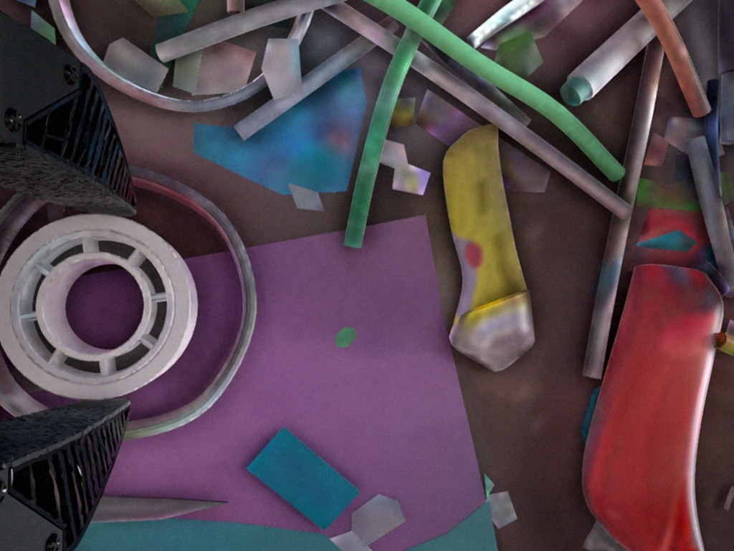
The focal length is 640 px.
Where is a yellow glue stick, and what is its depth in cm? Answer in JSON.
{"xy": [464, 189], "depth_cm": 21.6}
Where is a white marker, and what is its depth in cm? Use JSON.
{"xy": [606, 54], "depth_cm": 22.9}
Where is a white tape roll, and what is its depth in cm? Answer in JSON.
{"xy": [118, 371], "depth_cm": 17.8}
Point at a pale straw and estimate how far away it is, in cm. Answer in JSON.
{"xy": [562, 162], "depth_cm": 22.3}
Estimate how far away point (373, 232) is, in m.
0.223
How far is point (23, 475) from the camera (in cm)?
12.9
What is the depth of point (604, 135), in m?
0.240
